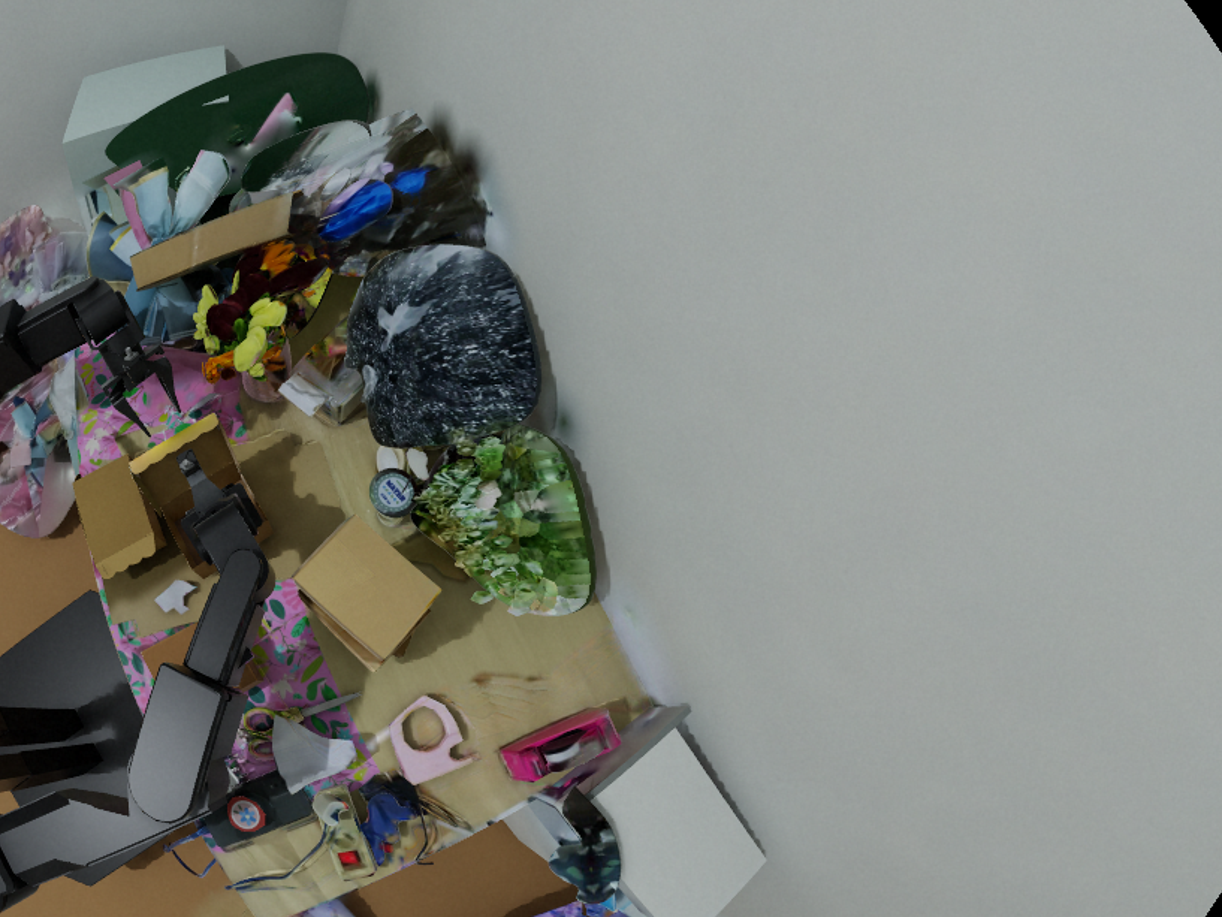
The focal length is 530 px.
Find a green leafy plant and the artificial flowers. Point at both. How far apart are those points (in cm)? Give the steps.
Green leafy plant: pixel (537, 515), depth ≈ 74.5 cm
Artificial flowers: pixel (256, 256), depth ≈ 67.5 cm
Offset in the image plane ≈ 58.9 cm
Depth offset = 74.5 − 67.5 = 7.0 cm
Distance = √(offset in the image plane² + depth offset²) = √(58.9² + 7.0²) = 59.3 cm
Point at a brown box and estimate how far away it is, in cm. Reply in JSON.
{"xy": [346, 581], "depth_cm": 57.6}
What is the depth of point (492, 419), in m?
0.719
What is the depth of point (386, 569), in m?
0.601
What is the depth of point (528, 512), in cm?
74.3
